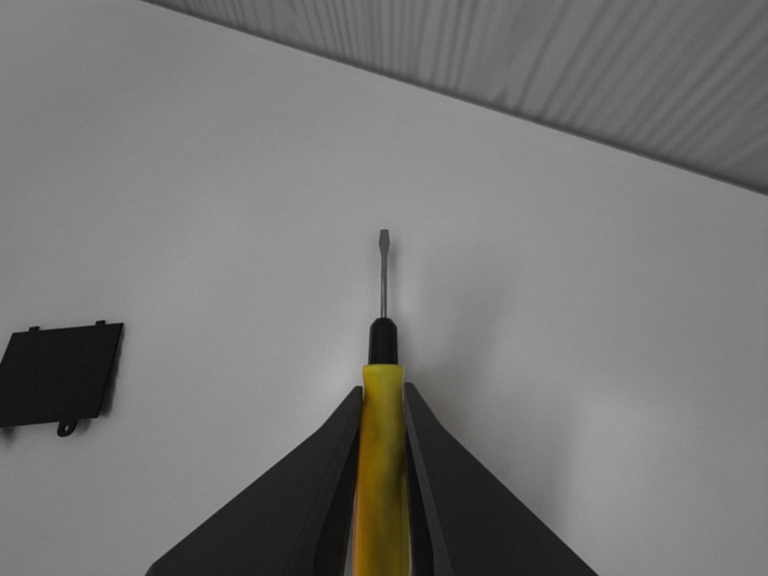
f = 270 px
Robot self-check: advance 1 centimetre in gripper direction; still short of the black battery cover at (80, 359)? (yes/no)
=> Yes.
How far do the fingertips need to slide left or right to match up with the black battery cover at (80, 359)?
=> Left 15.4 centimetres.
